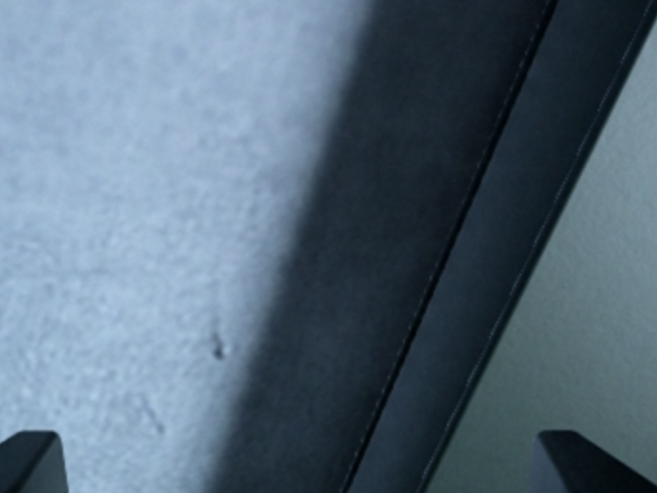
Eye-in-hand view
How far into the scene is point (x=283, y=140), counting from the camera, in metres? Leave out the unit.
0.207
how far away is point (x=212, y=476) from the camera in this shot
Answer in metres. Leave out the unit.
0.252
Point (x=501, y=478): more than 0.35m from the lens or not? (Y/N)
N.
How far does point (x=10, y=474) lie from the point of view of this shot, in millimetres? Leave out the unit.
104
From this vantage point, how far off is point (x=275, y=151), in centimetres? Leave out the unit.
20.8
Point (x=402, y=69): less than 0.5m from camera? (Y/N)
Y.
